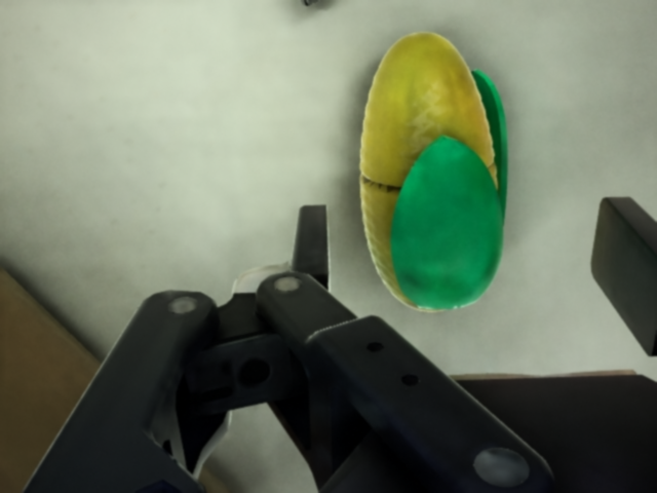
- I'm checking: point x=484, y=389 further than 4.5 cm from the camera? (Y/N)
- Y
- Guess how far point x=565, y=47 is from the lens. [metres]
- 0.212 m
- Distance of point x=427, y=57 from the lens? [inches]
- 6.8 in
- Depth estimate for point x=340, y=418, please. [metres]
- 0.105 m
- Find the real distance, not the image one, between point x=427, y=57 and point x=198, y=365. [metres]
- 0.099 m
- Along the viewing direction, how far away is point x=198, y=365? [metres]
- 0.117 m
